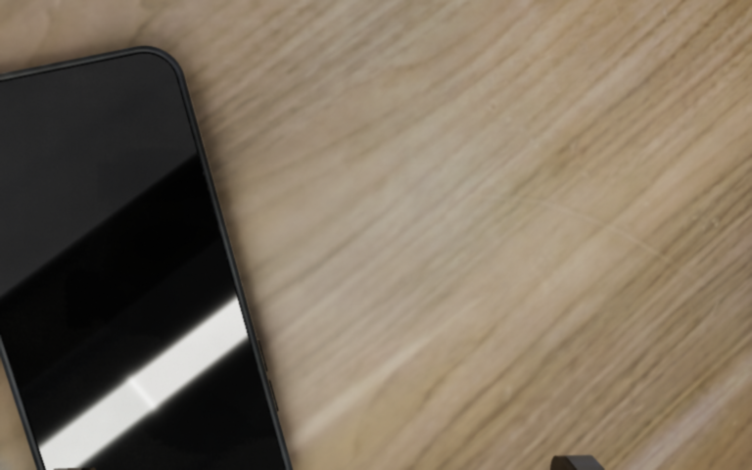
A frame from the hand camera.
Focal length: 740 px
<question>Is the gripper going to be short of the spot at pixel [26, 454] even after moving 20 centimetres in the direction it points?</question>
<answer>No.</answer>
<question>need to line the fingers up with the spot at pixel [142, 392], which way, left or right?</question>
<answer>Confirmed: left.</answer>
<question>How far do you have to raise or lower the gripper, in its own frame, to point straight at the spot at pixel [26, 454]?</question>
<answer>The up/down move of the end effector in its own frame that lines it up with the spot at pixel [26, 454] is 3.1 centimetres down.</answer>
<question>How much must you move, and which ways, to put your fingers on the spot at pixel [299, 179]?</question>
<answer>About 1.0 centimetres to the left, 6.1 centimetres up and 12.8 centimetres forward.</answer>
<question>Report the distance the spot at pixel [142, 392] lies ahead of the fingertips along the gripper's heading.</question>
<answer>Looks like 10.3 centimetres.</answer>
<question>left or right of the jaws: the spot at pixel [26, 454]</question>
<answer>Confirmed: left.</answer>
